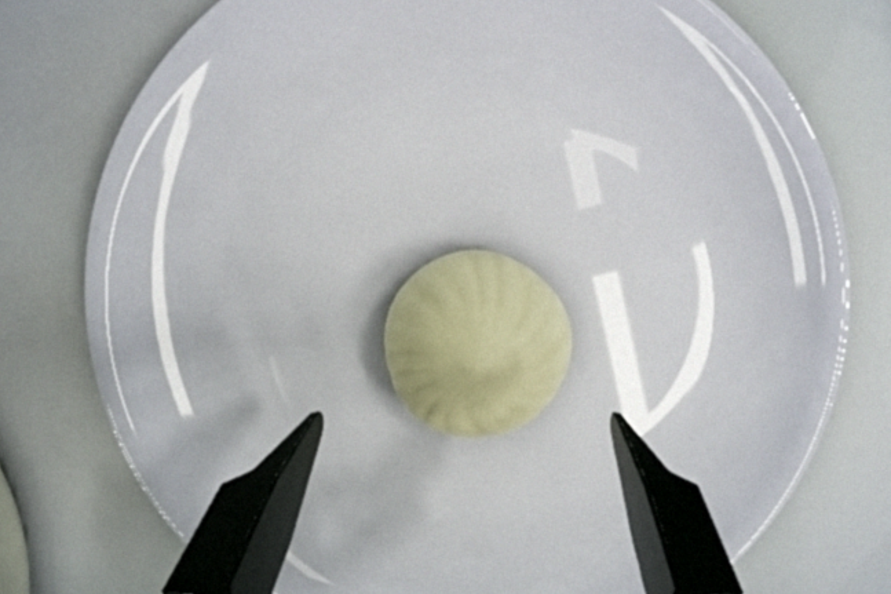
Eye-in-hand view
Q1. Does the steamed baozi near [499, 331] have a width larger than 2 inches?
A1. yes

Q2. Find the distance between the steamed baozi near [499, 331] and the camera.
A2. It's 186 millimetres away.

